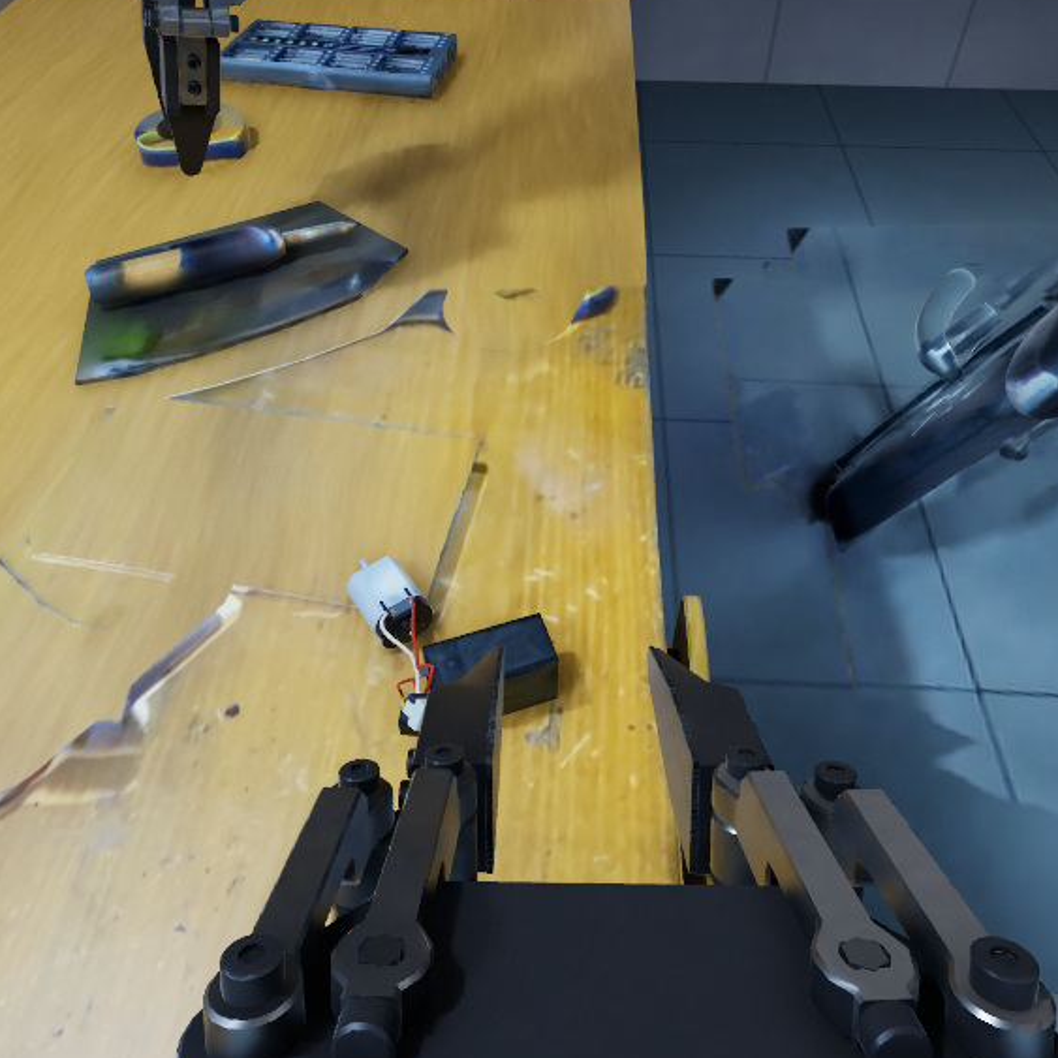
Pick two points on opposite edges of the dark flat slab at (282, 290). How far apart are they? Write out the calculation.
Actual span ≈ 15.4 cm
Opposite edges: (81, 345), (401, 258)
Span in pixels = √((401 - 81)² + (345 - 258)²) = 332 px
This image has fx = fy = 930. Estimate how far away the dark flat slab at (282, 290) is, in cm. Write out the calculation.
Distance from the camera = focal length · actual span / span in pixels = 930 · 15.4 / 332 = 43.1 cm
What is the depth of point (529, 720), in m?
0.294
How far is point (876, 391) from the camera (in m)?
1.680
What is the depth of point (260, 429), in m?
0.387
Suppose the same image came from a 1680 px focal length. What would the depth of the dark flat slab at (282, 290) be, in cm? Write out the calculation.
Distance from the camera = focal length · actual span / span in pixels = 1680 · 15.4 / 332 = 77.9 cm
